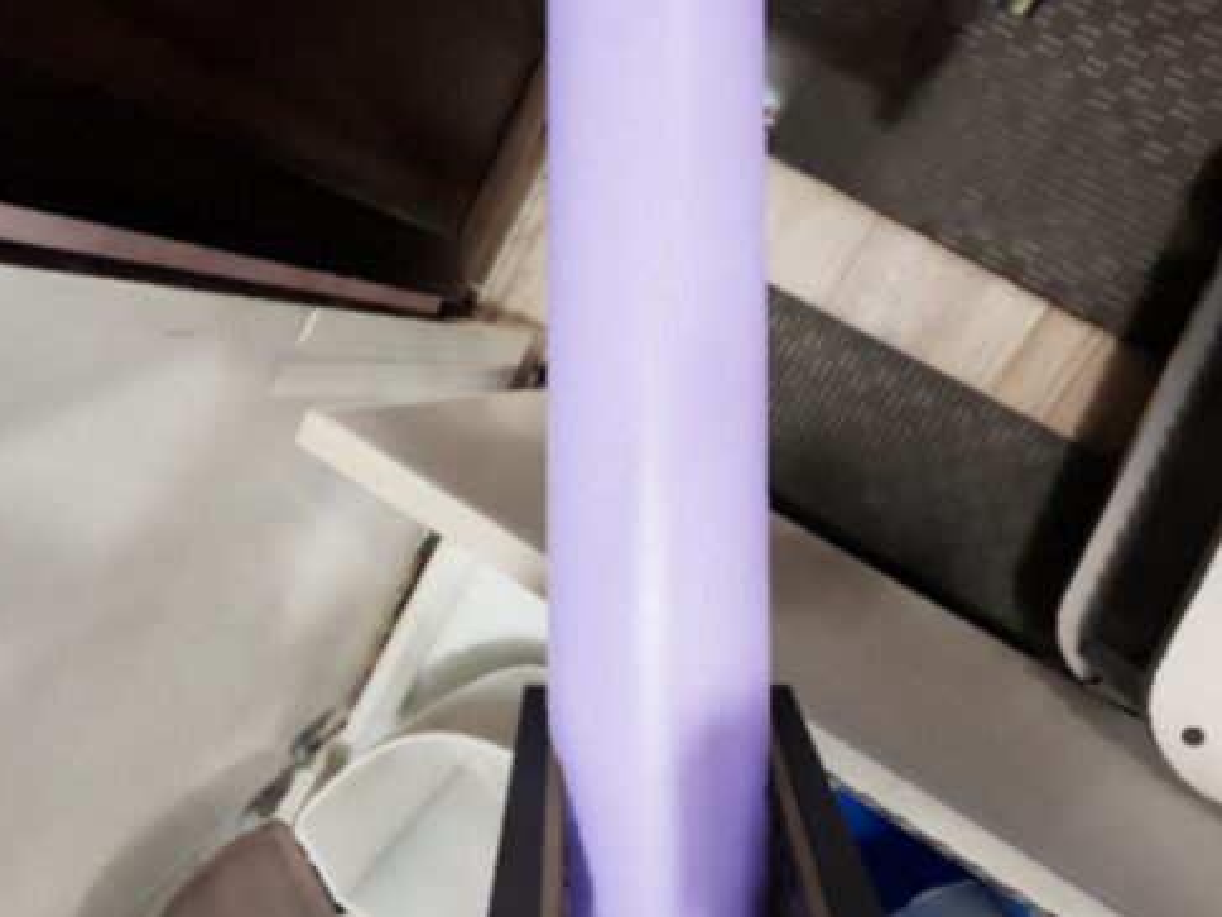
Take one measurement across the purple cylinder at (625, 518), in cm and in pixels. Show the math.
Real size ≈ 3.1 cm
Edge pixels: (548, 519), (767, 518)
Apparent size = sqrt((767 - 548)^2 + (519 - 518)^2) = 219 px
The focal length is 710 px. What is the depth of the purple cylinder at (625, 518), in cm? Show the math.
Distance from the camera = focal length * real size / apparent size = 710 * 3.1 / 219 = 10.1 cm
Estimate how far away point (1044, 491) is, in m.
0.69
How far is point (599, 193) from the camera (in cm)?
9.5
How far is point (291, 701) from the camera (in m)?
0.59
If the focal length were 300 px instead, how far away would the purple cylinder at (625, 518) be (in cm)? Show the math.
Distance from the camera = focal length * real size / apparent size = 300 * 3.1 / 219 = 4.2 cm
